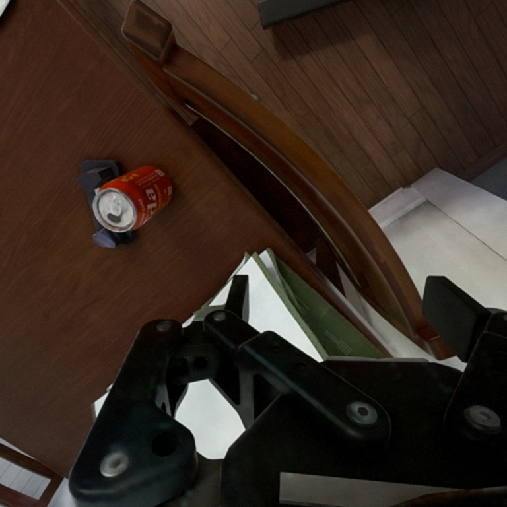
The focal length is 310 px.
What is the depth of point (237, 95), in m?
0.263
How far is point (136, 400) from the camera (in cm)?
7.6
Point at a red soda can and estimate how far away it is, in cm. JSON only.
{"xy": [136, 194], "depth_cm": 38.1}
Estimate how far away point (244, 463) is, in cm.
6.3
